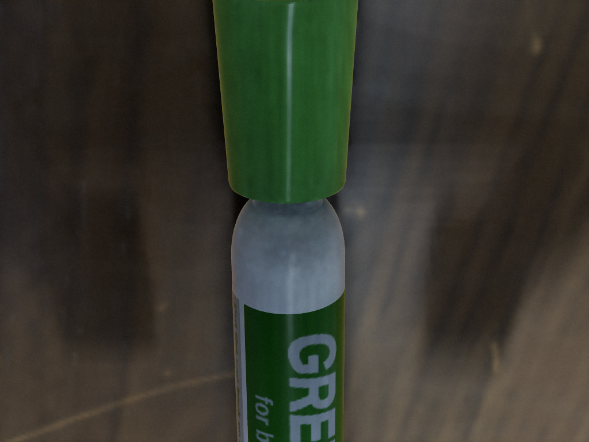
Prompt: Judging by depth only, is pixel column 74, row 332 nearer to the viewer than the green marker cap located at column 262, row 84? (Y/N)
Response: N

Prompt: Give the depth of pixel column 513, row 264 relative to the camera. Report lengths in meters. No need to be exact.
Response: Depth: 0.11 m.

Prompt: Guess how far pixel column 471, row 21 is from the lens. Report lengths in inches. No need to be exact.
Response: It's 4 in away.

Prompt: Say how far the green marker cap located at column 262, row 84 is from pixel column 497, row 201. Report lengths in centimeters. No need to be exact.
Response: About 4 cm.

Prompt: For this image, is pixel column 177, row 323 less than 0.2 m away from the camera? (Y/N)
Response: Y

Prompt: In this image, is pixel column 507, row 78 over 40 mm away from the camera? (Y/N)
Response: Y

